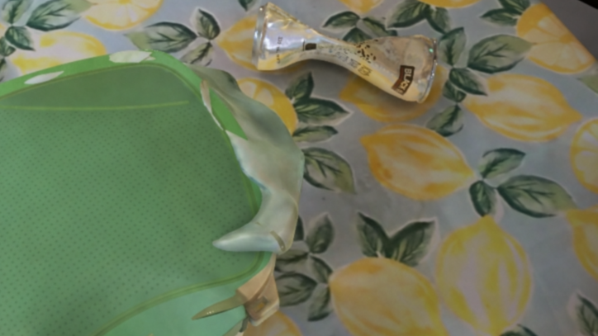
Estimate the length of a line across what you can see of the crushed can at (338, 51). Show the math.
True size ≈ 14.5 cm
Opposite edges: (254, 34), (435, 71)
Size in the image = √((435 - 254)² + (71 - 34)²) = 185 px
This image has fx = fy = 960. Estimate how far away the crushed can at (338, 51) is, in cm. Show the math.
Depth = focal length × true size / size in the image = 960 × 14.5 / 185 = 75.2 cm
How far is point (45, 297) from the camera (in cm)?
44.4
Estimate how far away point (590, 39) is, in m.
1.799
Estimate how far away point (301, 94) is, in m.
0.808
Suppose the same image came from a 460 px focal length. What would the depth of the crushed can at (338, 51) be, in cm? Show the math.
Depth = focal length × true size / size in the image = 460 × 14.5 / 185 = 36.1 cm
